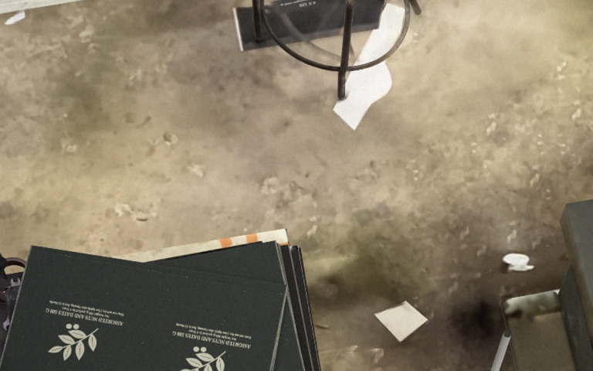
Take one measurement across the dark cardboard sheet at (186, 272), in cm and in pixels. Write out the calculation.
True size ≈ 55.6 cm
Edges: (30, 246), (287, 289)
Size in the image = √((287 − 30)² + (289 − 246)²) = 261 px
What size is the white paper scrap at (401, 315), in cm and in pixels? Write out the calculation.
True size ≈ 8.9 cm
Edges: (388, 329), (412, 306)
Size in the image = √((412 − 388)² + (329 − 306)²) = 33 px
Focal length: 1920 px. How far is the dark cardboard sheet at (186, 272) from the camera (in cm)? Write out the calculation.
Distance from the camera = focal length × true size ÷ size in the image = 1920 × 55.6 ÷ 261 = 409.0 cm
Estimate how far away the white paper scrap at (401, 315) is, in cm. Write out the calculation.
Distance from the camera = focal length × true size ÷ size in the image = 1920 × 8.9 ÷ 33 = 517.8 cm
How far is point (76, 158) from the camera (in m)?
5.167
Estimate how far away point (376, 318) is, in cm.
499.2
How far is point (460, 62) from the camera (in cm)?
530.2
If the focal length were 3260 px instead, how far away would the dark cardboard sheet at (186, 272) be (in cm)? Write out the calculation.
Distance from the camera = focal length × true size ÷ size in the image = 3260 × 55.6 ÷ 261 = 694.5 cm
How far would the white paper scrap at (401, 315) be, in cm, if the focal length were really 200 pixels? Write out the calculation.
Distance from the camera = focal length × true size ÷ size in the image = 200 × 8.9 ÷ 33 = 53.9 cm
